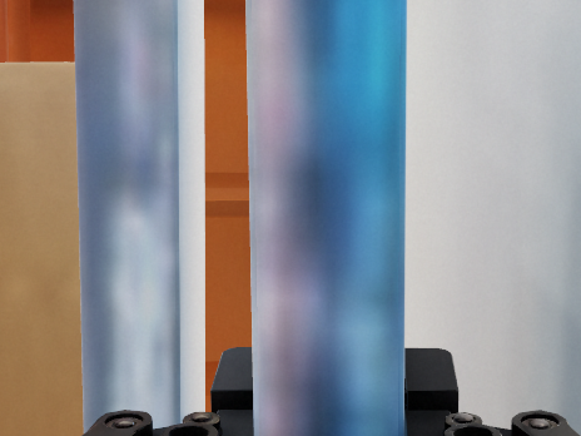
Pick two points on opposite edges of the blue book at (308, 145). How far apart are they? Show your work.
Physical size ≈ 2.0 cm
Edges: (248, 145), (406, 145)
Apparent size = 406 − 248 = 158 px
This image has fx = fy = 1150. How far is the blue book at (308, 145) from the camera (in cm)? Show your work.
Distance from the camera = focal length × physical size ÷ apparent size = 1150 × 2.0 ÷ 158 = 14.6 cm
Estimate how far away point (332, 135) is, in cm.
14.4
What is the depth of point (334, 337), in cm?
14.9
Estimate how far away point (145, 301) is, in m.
0.25
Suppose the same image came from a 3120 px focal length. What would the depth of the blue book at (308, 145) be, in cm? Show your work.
Distance from the camera = focal length × physical size ÷ apparent size = 3120 × 2.0 ÷ 158 = 39.5 cm
